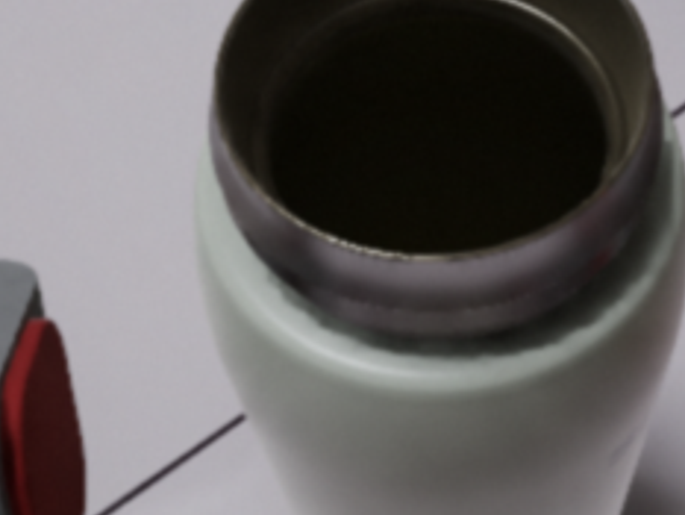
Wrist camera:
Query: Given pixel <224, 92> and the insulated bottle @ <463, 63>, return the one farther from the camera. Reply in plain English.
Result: Out of pixel <224, 92> and the insulated bottle @ <463, 63>, the one further from the camera is the insulated bottle @ <463, 63>.
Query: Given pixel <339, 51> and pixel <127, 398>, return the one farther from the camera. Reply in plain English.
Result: Out of pixel <339, 51> and pixel <127, 398>, the one further from the camera is pixel <127, 398>.
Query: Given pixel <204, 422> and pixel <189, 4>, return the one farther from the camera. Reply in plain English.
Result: Out of pixel <204, 422> and pixel <189, 4>, the one further from the camera is pixel <189, 4>.
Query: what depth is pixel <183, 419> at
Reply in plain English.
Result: The distance from the camera to pixel <183, 419> is 28.8cm.
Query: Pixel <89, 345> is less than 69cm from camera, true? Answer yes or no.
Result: yes
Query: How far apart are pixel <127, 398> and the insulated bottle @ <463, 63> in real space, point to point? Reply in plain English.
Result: As the crow flies, pixel <127, 398> to the insulated bottle @ <463, 63> is 15.5cm.
